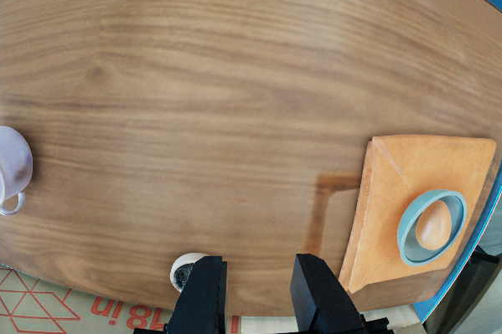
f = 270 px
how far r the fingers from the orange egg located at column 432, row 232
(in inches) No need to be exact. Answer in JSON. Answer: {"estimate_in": 6}
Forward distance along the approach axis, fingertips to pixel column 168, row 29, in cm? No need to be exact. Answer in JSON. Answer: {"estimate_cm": 8}
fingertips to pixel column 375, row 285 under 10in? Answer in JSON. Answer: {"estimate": true}
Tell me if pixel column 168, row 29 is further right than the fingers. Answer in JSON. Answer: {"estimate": false}
